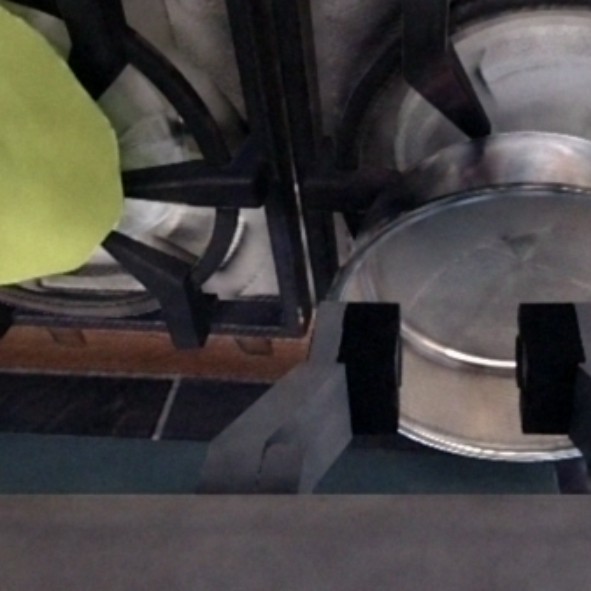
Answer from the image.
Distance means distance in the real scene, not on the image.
The Euclidean distance from point (486, 32) to point (569, 258) measures 6.4 centimetres.
Point (328, 28) appears at a camera distance of 18.5 centimetres.
How much farther point (67, 416) is than point (449, 234) from the camera: 11.8 centimetres.
Of point (486, 32) and point (11, 412), the one in front from the camera's view is point (486, 32).
From where the picture was taken, point (569, 258) is about 19.7 centimetres away.
From the lens, point (381, 181) is about 19.4 centimetres away.
The actual distance between point (449, 234) and point (67, 416) is close to 17.9 centimetres.
Point (328, 28) and point (381, 181) sit about 4.0 centimetres from each other.
